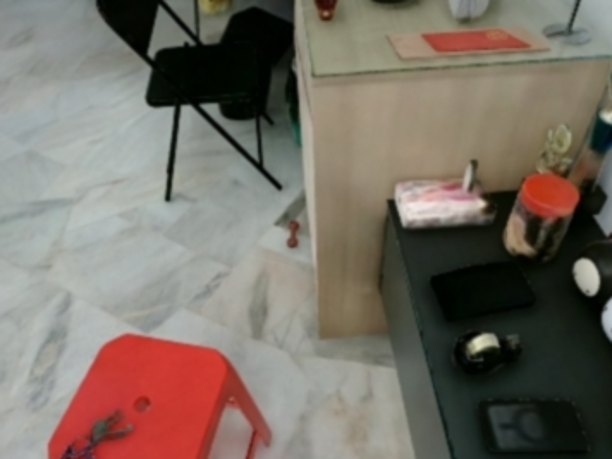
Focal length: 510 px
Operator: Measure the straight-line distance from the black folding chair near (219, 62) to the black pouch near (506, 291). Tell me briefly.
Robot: My estimate is 1372 millimeters.
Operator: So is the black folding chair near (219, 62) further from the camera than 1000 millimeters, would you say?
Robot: Yes.
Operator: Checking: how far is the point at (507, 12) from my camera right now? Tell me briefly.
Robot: I'd say 1062 millimeters.
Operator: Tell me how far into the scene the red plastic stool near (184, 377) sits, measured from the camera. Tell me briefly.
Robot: That's 1038 millimeters.
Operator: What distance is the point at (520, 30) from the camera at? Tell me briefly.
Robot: 995 millimeters or so.
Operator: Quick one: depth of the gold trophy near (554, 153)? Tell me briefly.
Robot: 992 millimeters, roughly.
